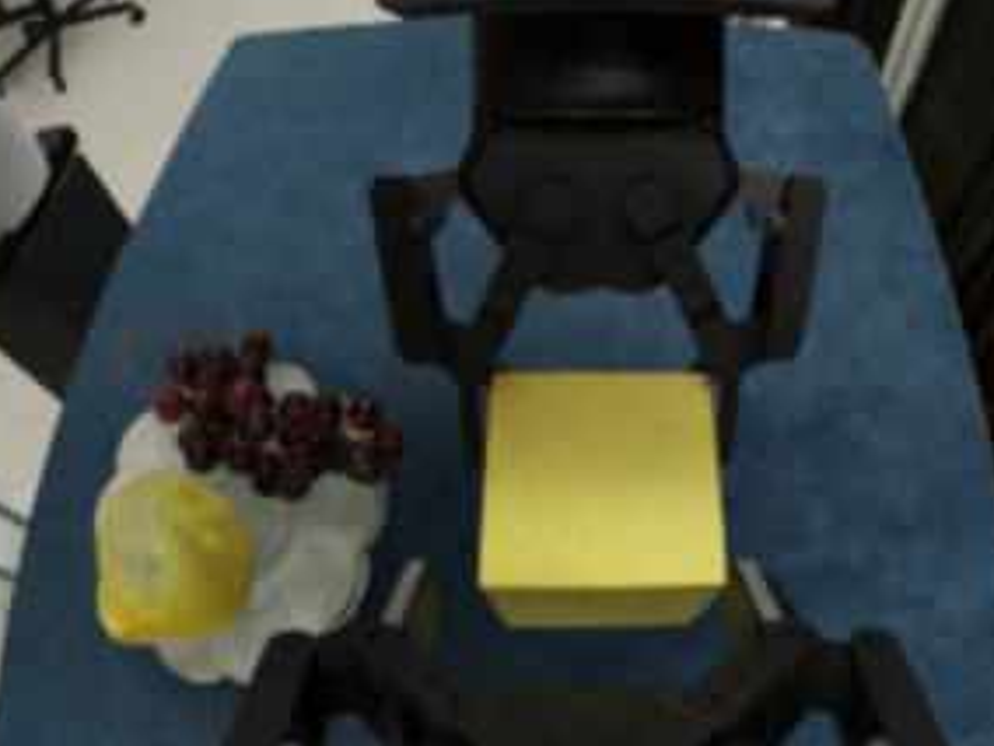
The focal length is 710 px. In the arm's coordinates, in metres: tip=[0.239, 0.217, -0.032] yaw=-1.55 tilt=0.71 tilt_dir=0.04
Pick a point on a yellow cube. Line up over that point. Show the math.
Yellow cube: at (638, 467)
Spot straight below the gripper: (581, 611)
Error right in the picture: about 0.018 m
Error up in the picture: about 0.032 m
Picture right, in the arm's axes = (cos(yaw), sin(yaw)) = (cos(-1.55), sin(-1.55)) = (0.021, -1.000)
Picture up, in the arm's axes = (-sin(yaw), cos(yaw)) = (1.000, 0.021)
Move = error right * picture right + error up * picture up = 0.018 * (0.021, -1.000) + 0.032 * (1.000, 0.021) = (0.032, -0.017) m
Target = tip + move = (0.239, 0.217) + (0.032, -0.017) = (0.271, 0.200) m
Length of the move = sqrt(0.032^2 + (-0.017)^2) = 0.036 m
Lined up to begin with (within 0.02 m)? 0.036 >= 0.02, so no
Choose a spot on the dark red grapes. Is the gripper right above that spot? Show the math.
Dark red grapes: at (253, 425)
Spot straight below the gripper: (581, 611)
Error right in the picture: about -0.144 m
Error up in the picture: about 0.077 m
Picture right, in the arm's axes = (cos(yaw), sin(yaw)) = (cos(-1.55), sin(-1.55)) = (0.021, -1.000)
Picture up, in the arm's axes = (-sin(yaw), cos(yaw)) = (1.000, 0.021)
Move = error right * picture right + error up * picture up = -0.144 * (0.021, -1.000) + 0.077 * (1.000, 0.021) = (0.074, 0.146) m
Target = tip + move = (0.239, 0.217) + (0.074, 0.146) = (0.313, 0.363) m
Length of the move = sqrt(0.074^2 + 0.146^2) = 0.164 m
Lined up (within 0.02 m)? 0.164 >= 0.02, so no
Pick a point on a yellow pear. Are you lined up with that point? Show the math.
Yellow pear: at (166, 534)
Spot straight below the gripper: (581, 611)
Error right in the picture: about -0.166 m
Error up in the picture: about 0.018 m
Picture right, in the arm's axes = (cos(yaw), sin(yaw)) = (cos(-1.55), sin(-1.55)) = (0.021, -1.000)
Picture up, in the arm's axes = (-sin(yaw), cos(yaw)) = (1.000, 0.021)
Move = error right * picture right + error up * picture up = -0.166 * (0.021, -1.000) + 0.018 * (1.000, 0.021) = (0.015, 0.166) m
Target = tip + move = (0.239, 0.217) + (0.015, 0.166) = (0.254, 0.383) m
Length of the move = sqrt(0.015^2 + 0.166^2) = 0.167 m
Lined up (within 0.02 m)? 0.167 >= 0.02, so no
